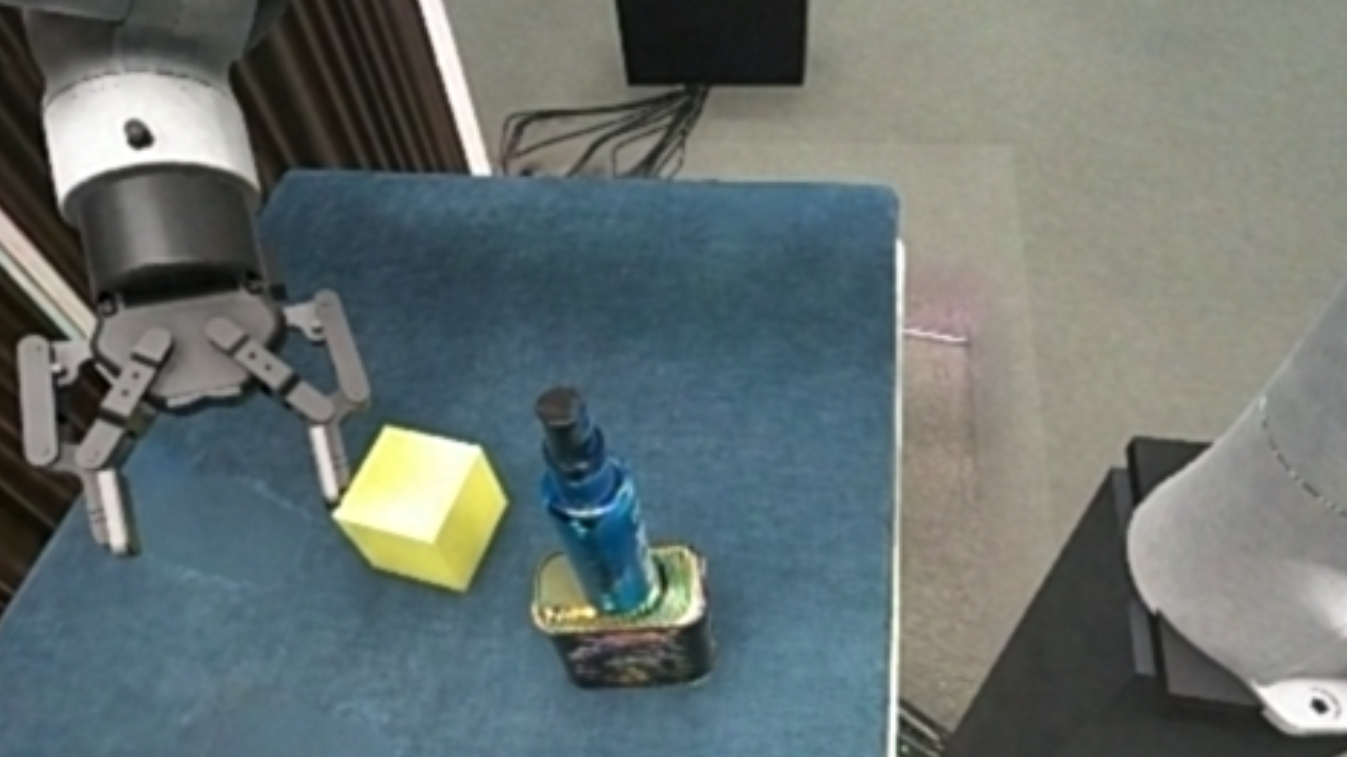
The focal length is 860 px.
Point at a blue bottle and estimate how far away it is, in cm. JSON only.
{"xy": [620, 559], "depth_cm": 40.0}
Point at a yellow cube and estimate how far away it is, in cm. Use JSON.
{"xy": [446, 492], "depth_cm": 52.9}
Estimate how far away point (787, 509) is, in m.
0.574
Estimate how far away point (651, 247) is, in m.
0.737
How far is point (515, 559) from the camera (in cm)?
57.6
